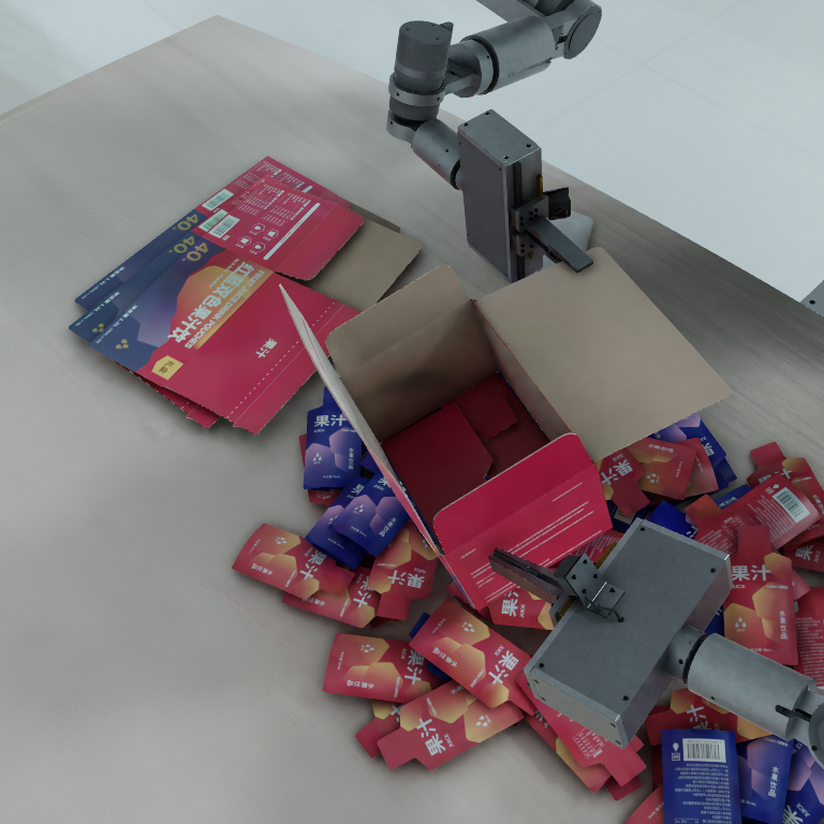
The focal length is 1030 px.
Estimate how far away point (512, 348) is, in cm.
95.9
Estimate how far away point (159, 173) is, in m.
1.567
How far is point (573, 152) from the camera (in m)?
2.629
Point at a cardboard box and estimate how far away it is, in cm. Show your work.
Position in the image: (633, 357)
Edges: (371, 453), (636, 285)
Size in the image = √((636 − 371)² + (453 − 285)²) = 314 px
True size ≈ 31.0 cm
Depth = focal length × true size / size in the image = 1030 × 31.0 / 314 = 101.7 cm
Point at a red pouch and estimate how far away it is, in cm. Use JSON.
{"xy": [661, 470], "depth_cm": 109.3}
